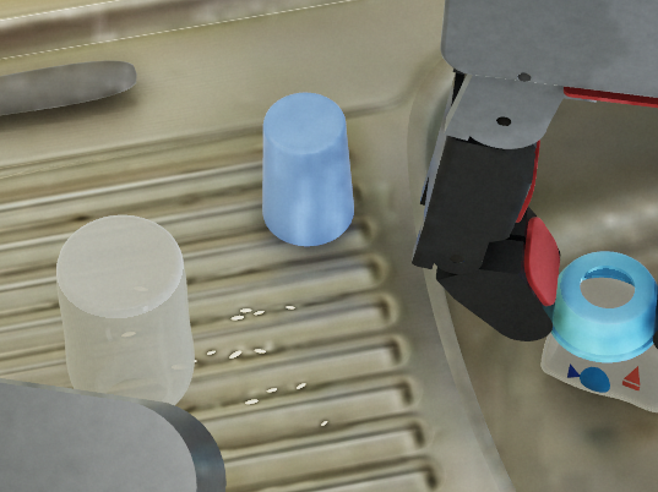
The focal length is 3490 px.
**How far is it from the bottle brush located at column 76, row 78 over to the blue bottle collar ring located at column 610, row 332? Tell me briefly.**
Around 0.30 metres.

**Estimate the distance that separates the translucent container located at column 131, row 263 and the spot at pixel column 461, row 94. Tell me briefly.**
Straight line: 0.17 metres.

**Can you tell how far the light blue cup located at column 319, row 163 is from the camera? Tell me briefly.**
It's 1.55 metres away.

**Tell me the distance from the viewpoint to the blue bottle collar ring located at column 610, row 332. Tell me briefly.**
I'd estimate 1.48 metres.

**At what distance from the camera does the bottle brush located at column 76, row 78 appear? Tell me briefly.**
1.63 metres from the camera.

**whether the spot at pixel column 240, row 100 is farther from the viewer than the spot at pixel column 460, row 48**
Yes

